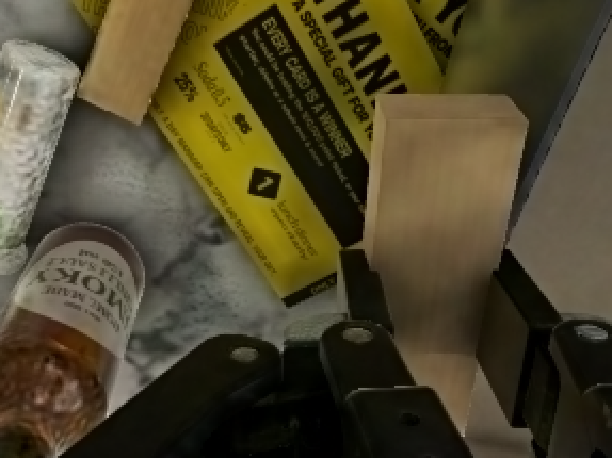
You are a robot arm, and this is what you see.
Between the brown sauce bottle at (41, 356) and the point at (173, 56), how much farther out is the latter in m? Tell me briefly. By about 0.05 m.
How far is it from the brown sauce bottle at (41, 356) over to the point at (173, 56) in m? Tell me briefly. 0.12 m or so.
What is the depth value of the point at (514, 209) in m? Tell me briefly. 0.20 m from the camera.
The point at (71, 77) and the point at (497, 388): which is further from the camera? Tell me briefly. Probably the point at (71, 77).
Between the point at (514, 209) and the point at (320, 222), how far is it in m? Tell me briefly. Close to 0.14 m.
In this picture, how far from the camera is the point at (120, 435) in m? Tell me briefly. Estimated at 0.10 m.
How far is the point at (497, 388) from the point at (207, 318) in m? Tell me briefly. Roughly 0.22 m in a straight line.
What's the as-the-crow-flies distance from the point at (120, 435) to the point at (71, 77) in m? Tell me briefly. About 0.21 m apart.
